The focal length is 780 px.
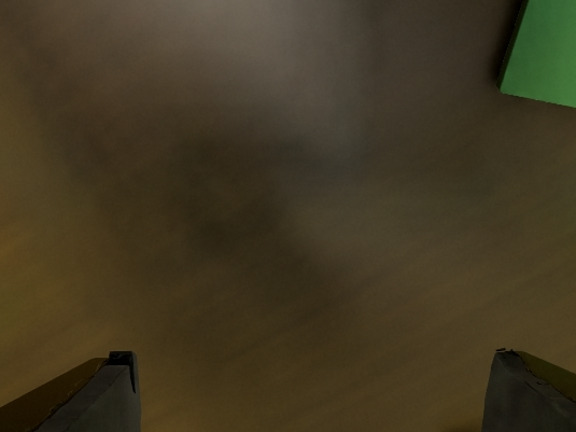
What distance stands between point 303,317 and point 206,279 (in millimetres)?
22

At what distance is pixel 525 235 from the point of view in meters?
0.156

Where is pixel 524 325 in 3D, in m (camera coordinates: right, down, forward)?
(0.050, 0.023, 0.165)

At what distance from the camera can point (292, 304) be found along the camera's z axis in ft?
0.534

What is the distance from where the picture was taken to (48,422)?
6.5 centimetres

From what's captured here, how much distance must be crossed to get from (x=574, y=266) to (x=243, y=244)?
6.8cm

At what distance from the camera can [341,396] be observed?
0.568ft

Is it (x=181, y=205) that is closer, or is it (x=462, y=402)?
(x=181, y=205)

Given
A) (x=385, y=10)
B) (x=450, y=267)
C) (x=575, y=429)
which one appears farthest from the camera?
(x=450, y=267)

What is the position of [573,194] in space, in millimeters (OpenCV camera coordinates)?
(56, -4, 152)

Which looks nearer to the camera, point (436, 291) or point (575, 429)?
point (575, 429)

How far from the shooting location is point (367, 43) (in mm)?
139

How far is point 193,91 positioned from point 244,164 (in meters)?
0.017

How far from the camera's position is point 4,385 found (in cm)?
17.2

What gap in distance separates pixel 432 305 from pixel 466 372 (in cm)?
1.9

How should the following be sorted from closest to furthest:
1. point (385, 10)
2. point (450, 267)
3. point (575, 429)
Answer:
point (575, 429) → point (385, 10) → point (450, 267)

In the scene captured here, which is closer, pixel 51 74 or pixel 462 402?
pixel 51 74

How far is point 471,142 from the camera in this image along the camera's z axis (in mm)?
147

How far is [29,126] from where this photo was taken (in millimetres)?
146

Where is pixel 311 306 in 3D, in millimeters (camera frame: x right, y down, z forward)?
(5, 19, 163)

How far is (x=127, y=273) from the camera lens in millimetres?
160

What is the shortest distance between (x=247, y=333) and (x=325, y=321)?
1.7 cm

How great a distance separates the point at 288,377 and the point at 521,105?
0.076 meters
